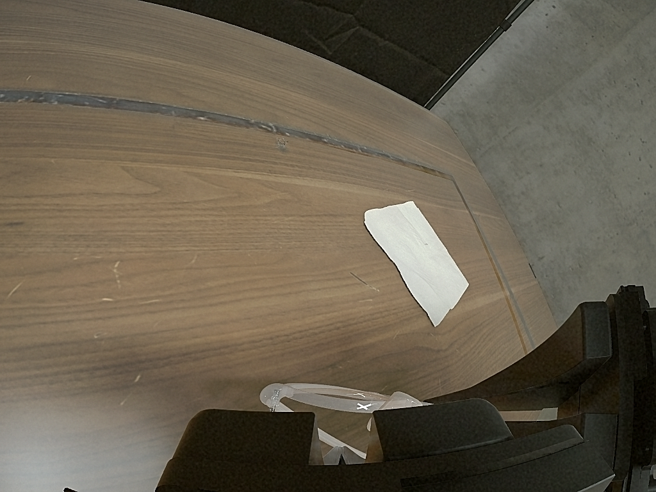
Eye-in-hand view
Query: What two moves in the plane perpendicular to the gripper's axis would put the TCP in line with the spot at pixel (x=315, y=147)? In mm, please. Format: JSON Count right and up as positive.
Result: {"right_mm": -20, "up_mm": 140}
Query: I'm the arm. In my wrist camera, how far is the spot at pixel (x=120, y=343) above or below where I'm pointing? In mm, please. Format: JSON Count up as positive.
Result: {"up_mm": 26}
Query: The white tissue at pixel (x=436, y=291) closer than 600 mm to the fingertips? Format: JSON
Result: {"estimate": true}
Query: After going 710 mm forward, am I still short of the spot at pixel (x=315, y=147)? Format: JSON
Result: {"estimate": false}
